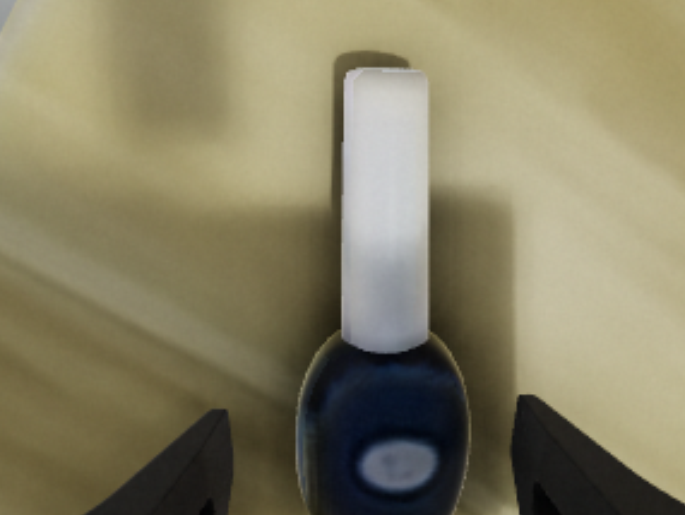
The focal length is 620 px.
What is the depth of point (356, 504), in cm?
11.4
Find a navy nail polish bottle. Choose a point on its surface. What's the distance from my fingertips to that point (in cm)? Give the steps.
Where the fingertips would meet: pixel (372, 428), depth ~ 11.3 cm
Navy nail polish bottle: pixel (373, 487), depth ~ 11.3 cm
Ahead = object depth - fingertip depth = 11.3 - 11.3 = 0.0 cm
Right of the fingertips ~ 0.0 cm
Down from the fingertips ~ 1.1 cm
Total distance = sqrt(ahead**2 + right**2 + down**2) = sqrt(0.0**2 + 0.0**2 + 1.1**2) = 1.1 cm
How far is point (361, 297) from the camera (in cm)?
10.9
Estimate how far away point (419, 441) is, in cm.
11.2
